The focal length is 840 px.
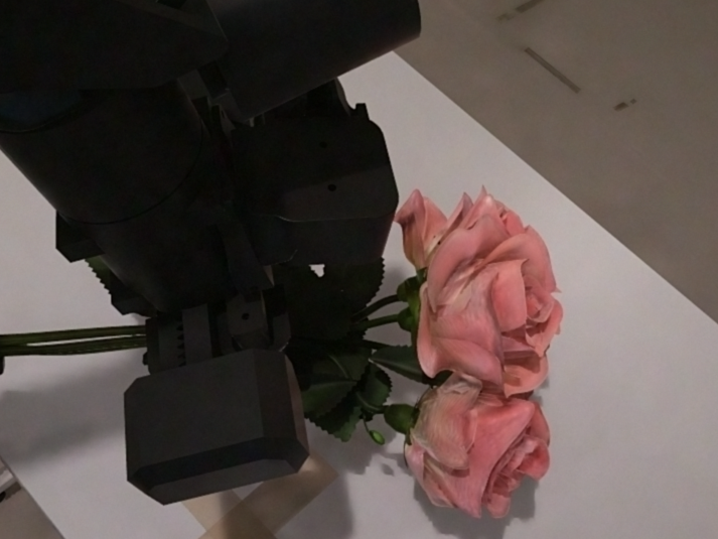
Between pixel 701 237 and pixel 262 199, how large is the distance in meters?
1.48

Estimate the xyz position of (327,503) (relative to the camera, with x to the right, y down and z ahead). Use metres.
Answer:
(-0.017, 0.126, 0.456)

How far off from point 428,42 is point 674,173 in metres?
0.57

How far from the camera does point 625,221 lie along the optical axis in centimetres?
159.6

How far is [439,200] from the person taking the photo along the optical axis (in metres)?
0.58

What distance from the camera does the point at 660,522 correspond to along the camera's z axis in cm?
48.2

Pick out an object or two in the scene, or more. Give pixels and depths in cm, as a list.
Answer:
- pink rose bouquet (469, 297): 36.0 cm

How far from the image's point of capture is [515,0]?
6.216 ft

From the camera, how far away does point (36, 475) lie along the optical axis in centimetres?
43.8

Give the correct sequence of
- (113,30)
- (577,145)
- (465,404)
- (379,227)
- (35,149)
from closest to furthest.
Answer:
1. (113,30)
2. (35,149)
3. (379,227)
4. (465,404)
5. (577,145)

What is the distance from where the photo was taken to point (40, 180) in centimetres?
25.0

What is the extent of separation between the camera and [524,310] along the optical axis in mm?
350

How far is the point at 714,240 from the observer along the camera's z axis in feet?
5.28

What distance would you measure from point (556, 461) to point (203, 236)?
290 millimetres

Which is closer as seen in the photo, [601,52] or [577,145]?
[577,145]

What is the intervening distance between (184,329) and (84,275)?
0.22m

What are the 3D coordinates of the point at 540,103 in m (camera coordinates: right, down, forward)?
(0.371, -0.341, 1.729)

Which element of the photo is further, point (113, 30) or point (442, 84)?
point (442, 84)
